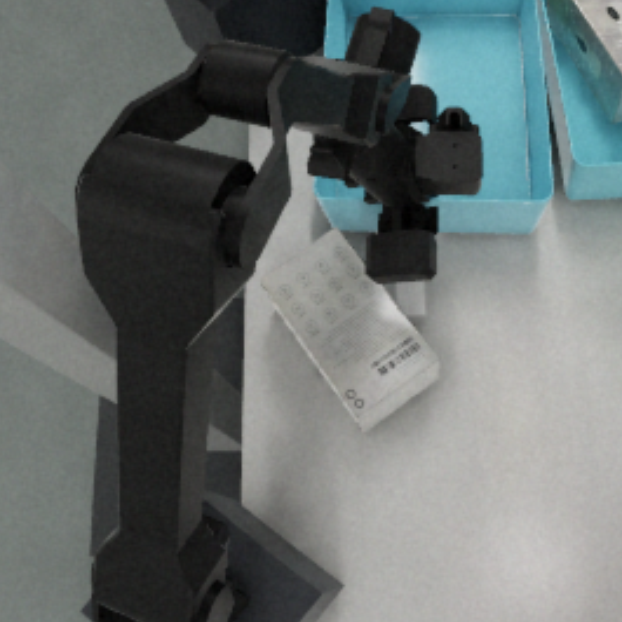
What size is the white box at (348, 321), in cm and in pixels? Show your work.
True span: about 17.6 cm
Edges: (300, 253), (405, 401)
Span in pixels = sqrt((405 - 300)^2 + (401 - 253)^2) = 181 px
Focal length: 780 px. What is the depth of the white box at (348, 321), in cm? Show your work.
Depth = focal length * true span / span in pixels = 780 * 17.6 / 181 = 75.8 cm
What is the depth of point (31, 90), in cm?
203.0
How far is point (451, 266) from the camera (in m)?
0.813
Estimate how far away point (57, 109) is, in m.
1.985
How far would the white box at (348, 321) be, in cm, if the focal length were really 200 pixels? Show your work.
Depth = focal length * true span / span in pixels = 200 * 17.6 / 181 = 19.4 cm
